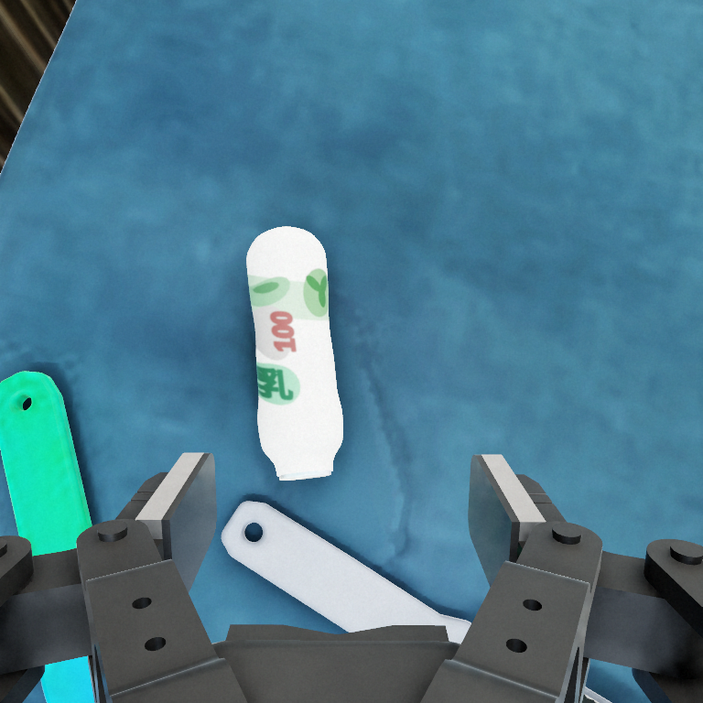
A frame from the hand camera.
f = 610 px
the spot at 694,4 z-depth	35 cm
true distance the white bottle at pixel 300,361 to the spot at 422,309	8 cm
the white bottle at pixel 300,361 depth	25 cm
